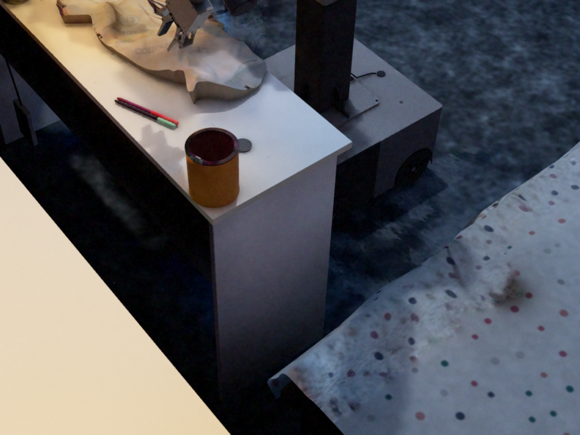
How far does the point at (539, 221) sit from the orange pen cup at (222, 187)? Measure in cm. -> 84
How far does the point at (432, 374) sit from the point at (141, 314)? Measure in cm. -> 99
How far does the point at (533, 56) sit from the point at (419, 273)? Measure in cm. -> 160
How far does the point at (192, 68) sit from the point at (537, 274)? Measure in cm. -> 91
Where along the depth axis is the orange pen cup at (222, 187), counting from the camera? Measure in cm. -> 197
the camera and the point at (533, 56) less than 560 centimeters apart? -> yes
